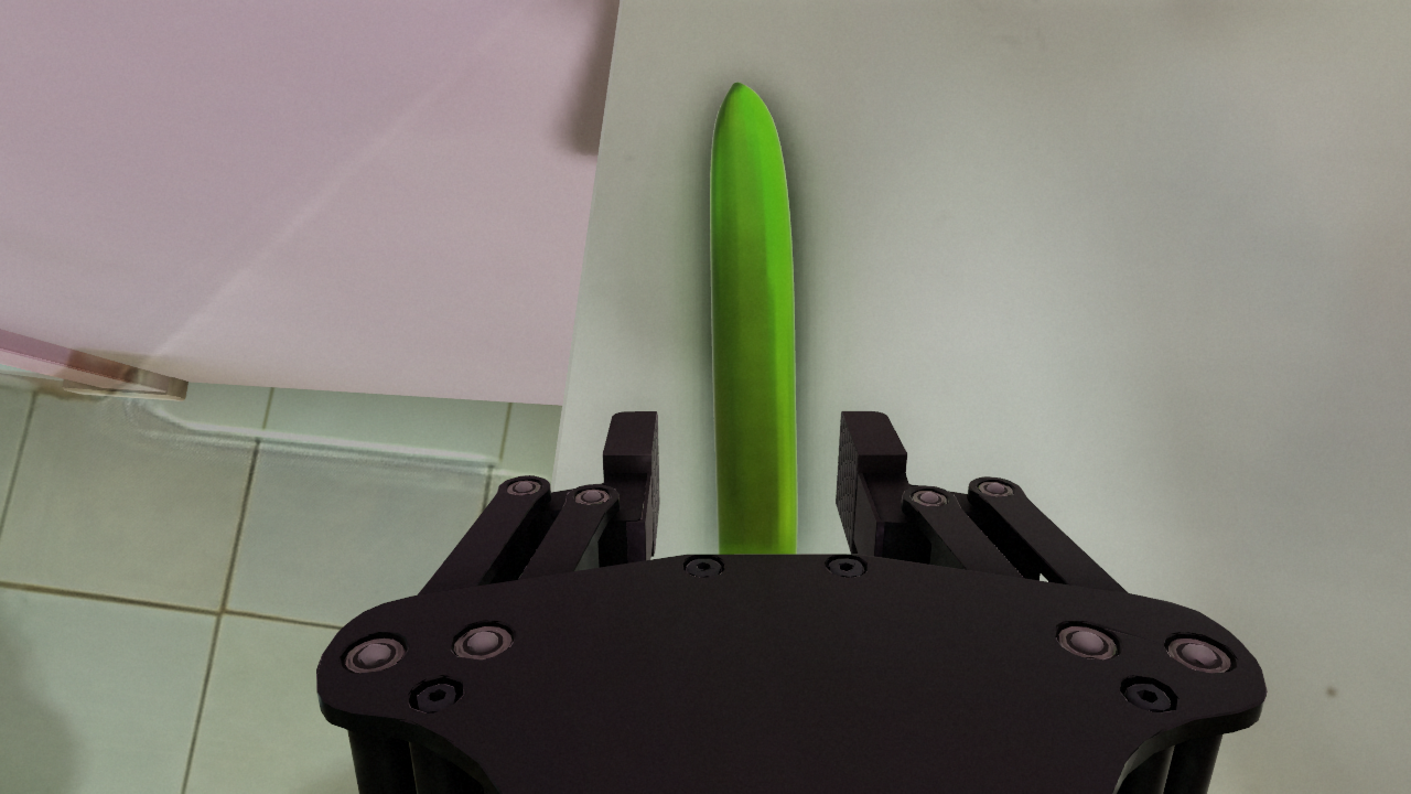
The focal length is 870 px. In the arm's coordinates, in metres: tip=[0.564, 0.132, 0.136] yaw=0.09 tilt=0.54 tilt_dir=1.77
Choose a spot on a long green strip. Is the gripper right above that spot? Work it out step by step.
Long green strip: pixel (766, 325)
Where the gripper would land: (752, 482)
Error right in the image ≈ 0.004 m
Error up in the image ≈ 0.034 m
Image right, in the arm's axes = (cos(yaw), sin(yaw)) = (cos(0.09), sin(0.09)) = (0.996, 0.090)
Image up, in the arm's axes = (-sin(yaw), cos(yaw)) = (-0.090, 0.996)
Move = error right * image right + error up * image up = 0.004 * (0.996, 0.090) + 0.034 * (-0.090, 0.996) = (0.001, 0.034) m
Goal = tip + move = (0.564, 0.132) + (0.001, 0.034) = (0.565, 0.166) m
Distance to move = sqrt(0.001^2 + 0.034^2) = 0.034 m
Lined up (within 0.02 m)? 0.034 >= 0.02, so no
